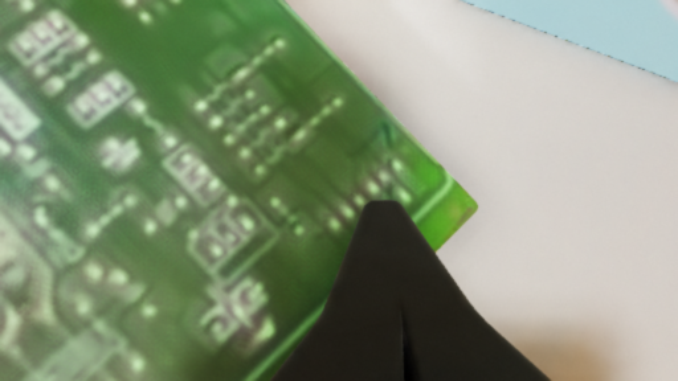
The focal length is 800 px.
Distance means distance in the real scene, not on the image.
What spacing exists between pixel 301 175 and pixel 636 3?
7.1cm

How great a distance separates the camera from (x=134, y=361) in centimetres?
11.2

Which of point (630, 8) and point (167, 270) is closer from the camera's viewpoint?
point (167, 270)

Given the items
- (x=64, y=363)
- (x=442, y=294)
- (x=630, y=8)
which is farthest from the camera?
(x=630, y=8)

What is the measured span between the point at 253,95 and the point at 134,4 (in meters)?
0.02

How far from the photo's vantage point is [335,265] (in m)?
0.12

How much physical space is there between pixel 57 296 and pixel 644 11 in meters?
0.11

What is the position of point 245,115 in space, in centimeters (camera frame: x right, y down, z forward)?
(-1.5, -1.2, 12.4)

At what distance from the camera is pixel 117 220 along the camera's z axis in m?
0.12

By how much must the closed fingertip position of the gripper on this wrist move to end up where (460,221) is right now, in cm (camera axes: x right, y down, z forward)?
(1.3, -0.1, 1.4)

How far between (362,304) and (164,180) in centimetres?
5.2

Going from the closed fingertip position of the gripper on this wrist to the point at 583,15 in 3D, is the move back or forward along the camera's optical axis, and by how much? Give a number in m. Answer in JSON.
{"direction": "forward", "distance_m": 0.032}

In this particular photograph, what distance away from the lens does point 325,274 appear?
0.396 ft

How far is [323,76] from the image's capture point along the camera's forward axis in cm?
12.8

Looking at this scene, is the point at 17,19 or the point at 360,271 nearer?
the point at 360,271

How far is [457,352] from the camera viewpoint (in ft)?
0.23

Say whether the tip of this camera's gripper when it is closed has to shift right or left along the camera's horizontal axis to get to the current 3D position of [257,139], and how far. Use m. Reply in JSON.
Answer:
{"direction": "left", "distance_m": 0.019}

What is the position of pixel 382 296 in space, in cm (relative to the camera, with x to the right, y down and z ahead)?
(0.4, 1.1, 8.0)

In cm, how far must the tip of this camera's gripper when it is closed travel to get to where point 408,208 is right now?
1.4

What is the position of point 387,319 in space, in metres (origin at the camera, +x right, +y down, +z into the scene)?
(0.005, 0.012, 0.075)

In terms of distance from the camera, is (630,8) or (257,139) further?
(630,8)

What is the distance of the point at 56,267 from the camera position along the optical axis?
114 mm

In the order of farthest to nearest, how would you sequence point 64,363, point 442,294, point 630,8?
point 630,8 → point 64,363 → point 442,294

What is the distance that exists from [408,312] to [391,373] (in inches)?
0.43

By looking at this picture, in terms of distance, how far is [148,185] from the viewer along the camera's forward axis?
0.12 m

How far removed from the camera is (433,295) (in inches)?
3.15
